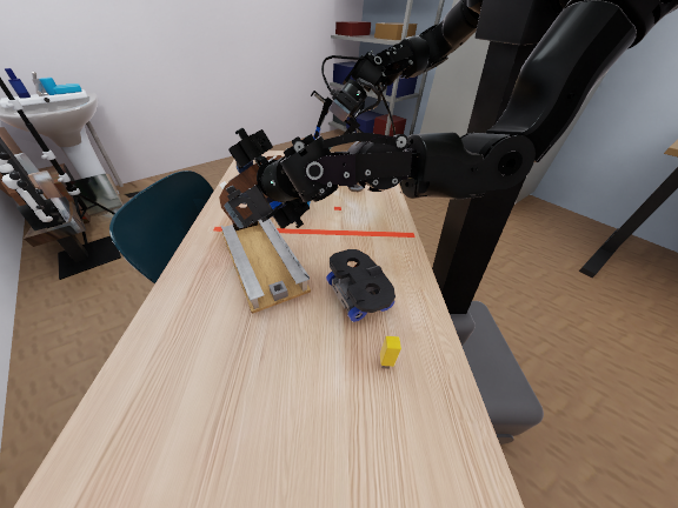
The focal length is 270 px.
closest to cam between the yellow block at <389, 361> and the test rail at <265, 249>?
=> yellow block
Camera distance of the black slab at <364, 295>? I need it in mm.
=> 459
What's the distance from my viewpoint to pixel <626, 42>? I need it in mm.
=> 297
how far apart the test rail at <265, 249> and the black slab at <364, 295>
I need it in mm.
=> 271
